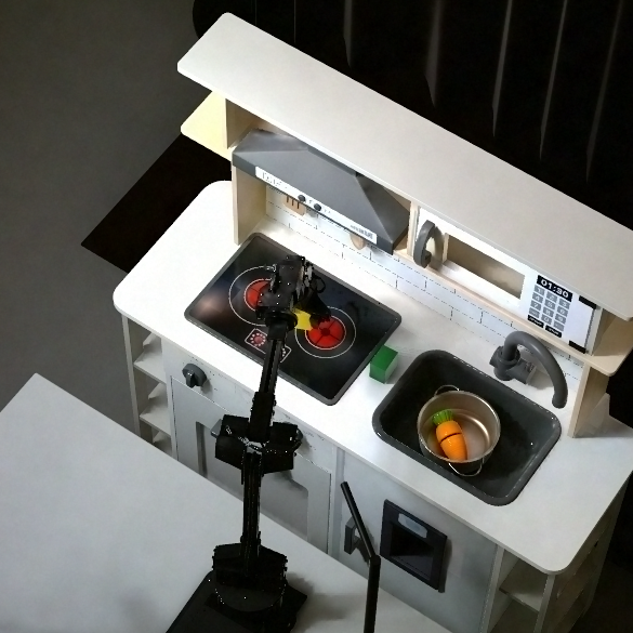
Is the camera more than 1 m away from the green block @ column 383, row 360? Answer yes or no. Answer: Yes.
What's the camera depth reading for the tap spout @ column 541, row 354? Reply in plain English. Answer: The tap spout @ column 541, row 354 sits about 2.93 m away.
Looking at this photo, what's the depth of point column 5, row 54? Reply in plain English. Answer: Roughly 4.09 m from the viewpoint.
Compute the depth of the microwave door @ column 450, row 247 in camera coordinates. Reply in plain English. Answer: The microwave door @ column 450, row 247 sits about 2.80 m away.
the depth at point column 346, row 374? Reply in plain English. Answer: Depth: 3.06 m.
